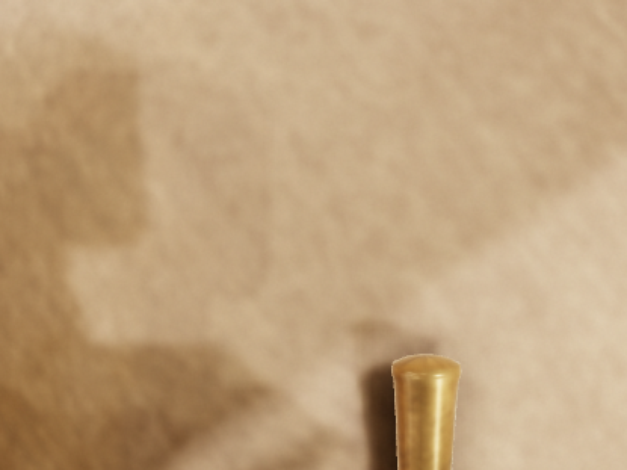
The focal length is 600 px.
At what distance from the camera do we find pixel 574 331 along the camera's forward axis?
0.110 m

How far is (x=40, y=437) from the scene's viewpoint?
12.9 cm

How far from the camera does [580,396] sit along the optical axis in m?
0.109

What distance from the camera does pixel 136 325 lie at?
0.125m

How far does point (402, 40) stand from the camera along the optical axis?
117mm

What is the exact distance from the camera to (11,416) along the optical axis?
0.429 feet

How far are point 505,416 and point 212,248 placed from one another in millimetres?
69

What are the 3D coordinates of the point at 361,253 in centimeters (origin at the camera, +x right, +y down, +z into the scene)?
(1.0, 0.4, 11.7)

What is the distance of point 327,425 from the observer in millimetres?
117

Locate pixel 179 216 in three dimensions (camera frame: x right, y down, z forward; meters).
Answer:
(-0.028, -0.004, 0.124)

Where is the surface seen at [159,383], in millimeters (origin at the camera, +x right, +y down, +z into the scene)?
(-34, 31, 124)

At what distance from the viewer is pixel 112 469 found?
126 mm

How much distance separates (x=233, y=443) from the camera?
12.1 cm
